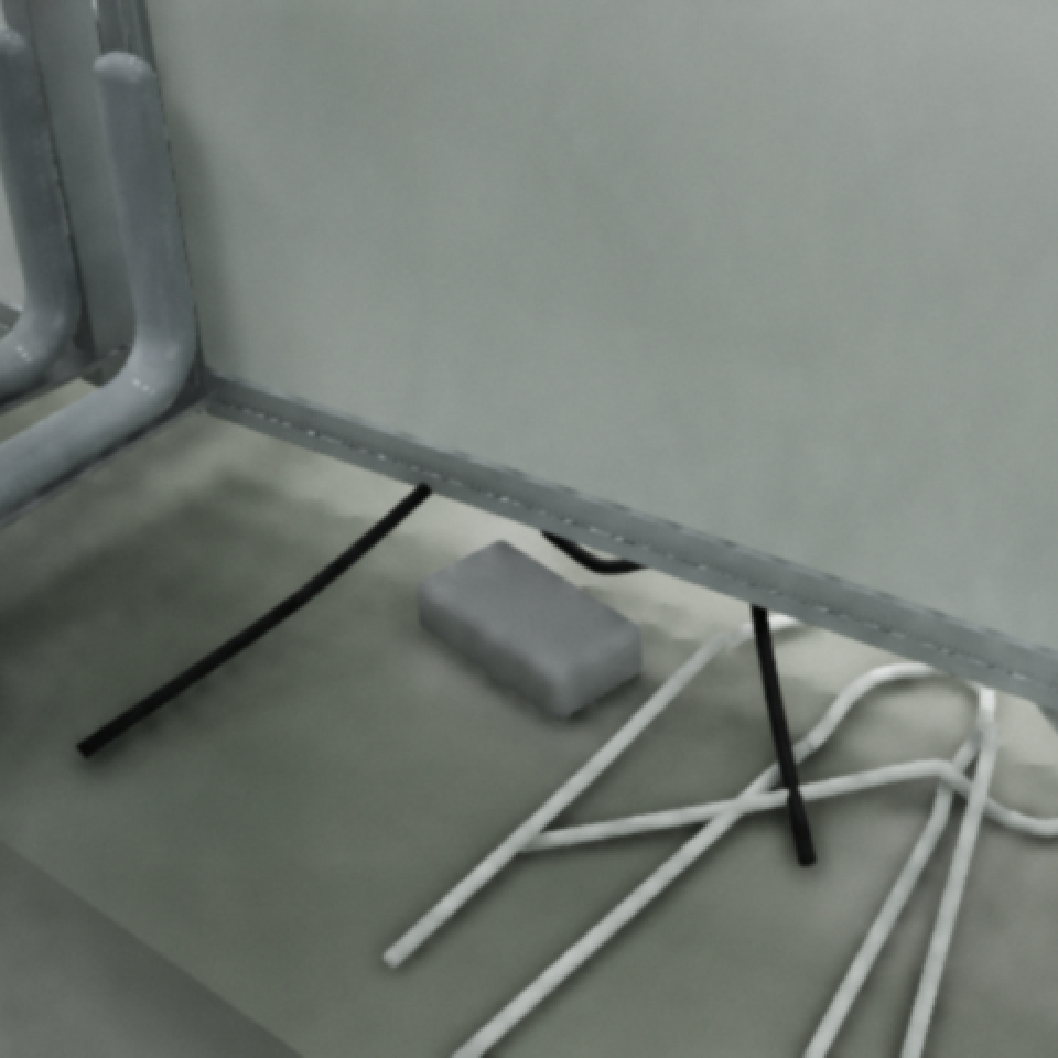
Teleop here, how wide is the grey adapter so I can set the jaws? Around 64 millimetres
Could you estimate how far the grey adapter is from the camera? Around 863 millimetres
